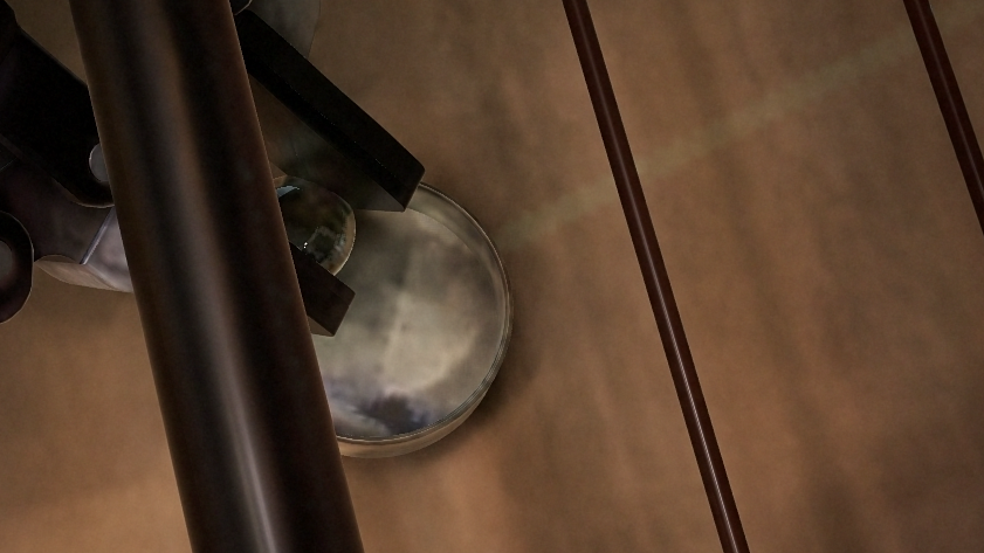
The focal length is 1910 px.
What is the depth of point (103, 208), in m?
0.24
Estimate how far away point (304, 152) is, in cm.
26.5
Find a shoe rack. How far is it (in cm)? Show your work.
Pixel: (248, 462)
Endpoints: (148, 357), (307, 318)
Span in pixels = sqrt((307 - 148)**2 + (357 - 318)**2) = 164 px
True span ~ 1.4 cm
Depth = focal length * true span / span in pixels = 1910 * 1.4 / 164 = 16.3 cm
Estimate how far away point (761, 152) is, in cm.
32.3
